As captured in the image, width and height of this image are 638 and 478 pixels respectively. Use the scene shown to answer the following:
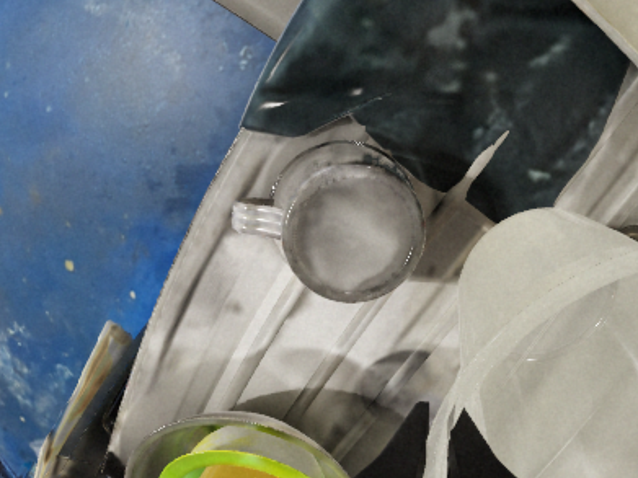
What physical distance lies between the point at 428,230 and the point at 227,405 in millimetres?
199

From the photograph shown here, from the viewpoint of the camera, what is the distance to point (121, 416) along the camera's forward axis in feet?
1.120

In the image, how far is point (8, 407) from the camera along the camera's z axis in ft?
4.753

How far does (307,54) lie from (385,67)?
0.140 feet

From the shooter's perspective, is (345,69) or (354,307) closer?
(345,69)

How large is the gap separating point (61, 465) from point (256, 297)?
1.694ft

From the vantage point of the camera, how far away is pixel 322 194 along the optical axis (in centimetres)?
21.1

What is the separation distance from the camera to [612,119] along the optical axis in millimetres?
233

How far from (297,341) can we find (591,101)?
0.244 metres

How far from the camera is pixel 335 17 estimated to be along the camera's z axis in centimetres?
22.8

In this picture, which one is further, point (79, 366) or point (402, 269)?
point (79, 366)

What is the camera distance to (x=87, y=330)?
127.5 centimetres

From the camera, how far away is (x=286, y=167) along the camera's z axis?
0.262 m

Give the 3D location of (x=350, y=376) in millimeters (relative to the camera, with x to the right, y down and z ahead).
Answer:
(20, 96, 313)

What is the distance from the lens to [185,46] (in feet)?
3.273

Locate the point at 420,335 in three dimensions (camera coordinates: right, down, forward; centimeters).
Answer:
(6.7, 6.5, 29.7)

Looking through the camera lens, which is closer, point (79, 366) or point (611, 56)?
point (611, 56)
